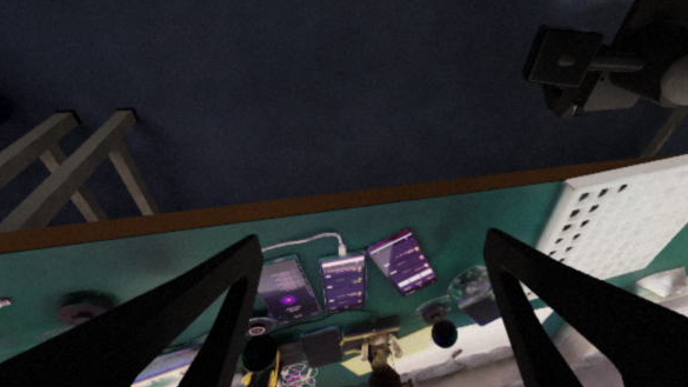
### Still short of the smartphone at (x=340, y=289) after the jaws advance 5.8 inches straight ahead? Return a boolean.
True

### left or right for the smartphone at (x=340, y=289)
left

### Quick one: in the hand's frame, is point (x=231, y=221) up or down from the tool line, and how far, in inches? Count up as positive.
-5.5

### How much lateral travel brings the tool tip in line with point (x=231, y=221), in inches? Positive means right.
-6.6

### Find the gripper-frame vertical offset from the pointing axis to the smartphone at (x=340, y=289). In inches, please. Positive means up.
-12.3

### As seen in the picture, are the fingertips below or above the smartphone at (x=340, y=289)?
Above

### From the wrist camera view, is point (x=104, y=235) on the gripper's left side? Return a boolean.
True

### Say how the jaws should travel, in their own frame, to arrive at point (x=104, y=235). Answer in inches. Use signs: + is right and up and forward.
(-11.8, -5.4, 6.5)

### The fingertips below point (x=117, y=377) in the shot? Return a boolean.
False

